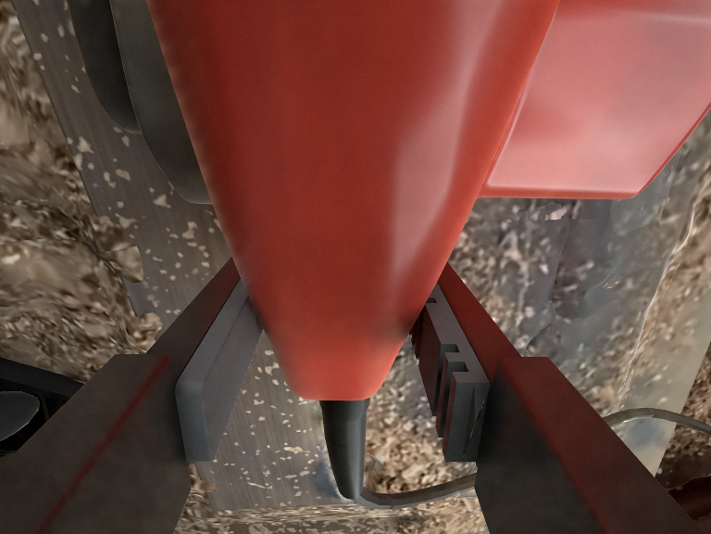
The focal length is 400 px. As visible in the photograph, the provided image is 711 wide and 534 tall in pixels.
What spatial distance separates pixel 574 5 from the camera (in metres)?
0.079

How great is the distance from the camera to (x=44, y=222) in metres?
0.204

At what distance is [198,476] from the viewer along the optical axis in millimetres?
283

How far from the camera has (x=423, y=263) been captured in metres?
0.046

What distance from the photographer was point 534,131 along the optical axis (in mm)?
98

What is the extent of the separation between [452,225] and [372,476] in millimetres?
282

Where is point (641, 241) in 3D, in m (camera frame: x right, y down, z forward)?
(0.139, -0.012, 0.195)

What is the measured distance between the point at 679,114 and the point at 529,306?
134 millimetres

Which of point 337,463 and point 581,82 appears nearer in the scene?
point 581,82

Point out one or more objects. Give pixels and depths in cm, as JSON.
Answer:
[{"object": "black planer cord", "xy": [374, 502], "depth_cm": 15.8}]

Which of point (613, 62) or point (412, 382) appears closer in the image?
point (613, 62)

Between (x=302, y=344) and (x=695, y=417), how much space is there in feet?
2.277

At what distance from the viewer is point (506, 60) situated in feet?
0.090

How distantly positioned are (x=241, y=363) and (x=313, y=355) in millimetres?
13

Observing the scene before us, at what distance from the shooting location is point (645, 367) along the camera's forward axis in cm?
26.5

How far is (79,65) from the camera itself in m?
0.157

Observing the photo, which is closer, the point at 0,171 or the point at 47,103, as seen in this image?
the point at 47,103

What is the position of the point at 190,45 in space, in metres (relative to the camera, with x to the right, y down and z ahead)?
(-0.011, -0.015, 0.027)
